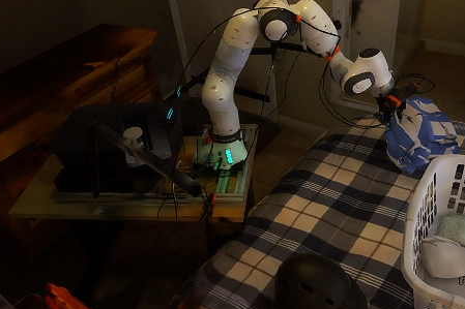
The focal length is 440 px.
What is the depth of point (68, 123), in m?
1.94
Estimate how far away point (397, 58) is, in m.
3.16
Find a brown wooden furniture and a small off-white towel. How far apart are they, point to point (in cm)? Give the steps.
Brown wooden furniture: at (26, 133), depth ≈ 232.2 cm
Small off-white towel: at (456, 260), depth ≈ 142.2 cm
Offset in the image plane ≈ 188.1 cm
Depth offset = 232.2 - 142.2 = 90.0 cm
Straight-line distance = √(offset in the image plane² + depth offset²) = √(188.1² + 90.0²) = 208.5 cm
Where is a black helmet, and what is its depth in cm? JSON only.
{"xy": [313, 280], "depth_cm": 129.4}
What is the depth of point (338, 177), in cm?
184.2
